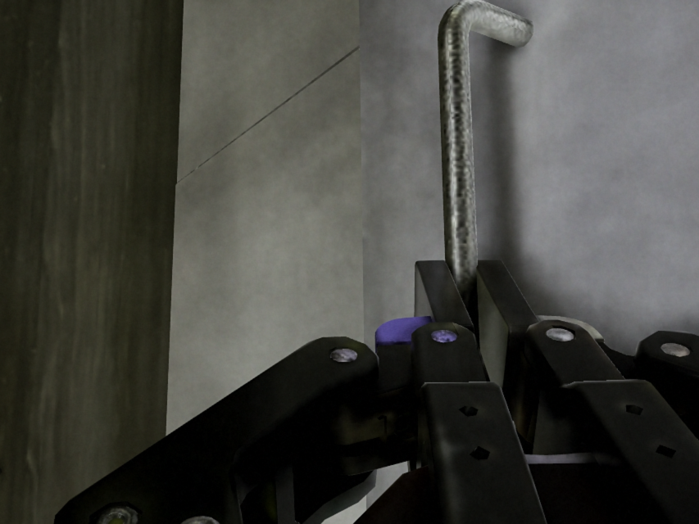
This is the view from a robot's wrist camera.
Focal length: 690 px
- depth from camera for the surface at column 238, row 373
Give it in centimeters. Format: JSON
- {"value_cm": 60.9}
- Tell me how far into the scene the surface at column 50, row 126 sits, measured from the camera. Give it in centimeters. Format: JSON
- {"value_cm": 83.6}
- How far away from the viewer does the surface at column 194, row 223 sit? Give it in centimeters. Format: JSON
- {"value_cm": 73.9}
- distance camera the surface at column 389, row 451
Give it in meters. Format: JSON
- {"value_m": 0.122}
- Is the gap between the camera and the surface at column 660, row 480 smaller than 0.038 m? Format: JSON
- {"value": false}
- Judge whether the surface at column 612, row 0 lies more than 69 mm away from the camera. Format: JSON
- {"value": true}
